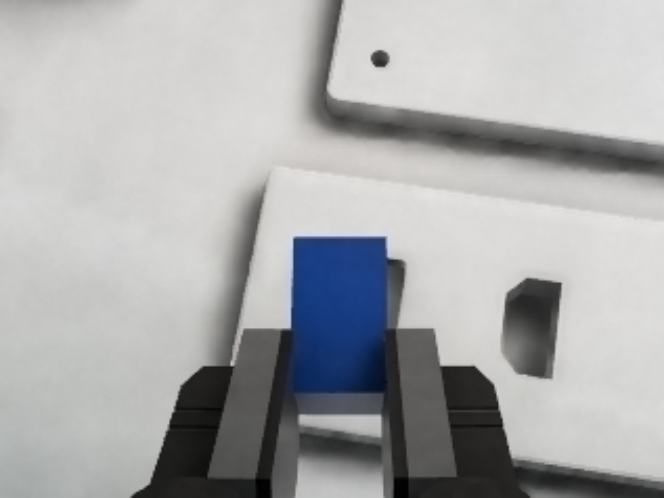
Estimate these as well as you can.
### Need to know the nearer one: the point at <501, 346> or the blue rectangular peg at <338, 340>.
blue rectangular peg at <338, 340>

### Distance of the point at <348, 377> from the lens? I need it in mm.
155

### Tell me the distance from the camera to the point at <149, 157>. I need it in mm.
245

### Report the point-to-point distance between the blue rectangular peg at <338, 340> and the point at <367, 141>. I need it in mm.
95

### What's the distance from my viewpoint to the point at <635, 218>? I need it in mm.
231

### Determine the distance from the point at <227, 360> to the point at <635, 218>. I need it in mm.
83

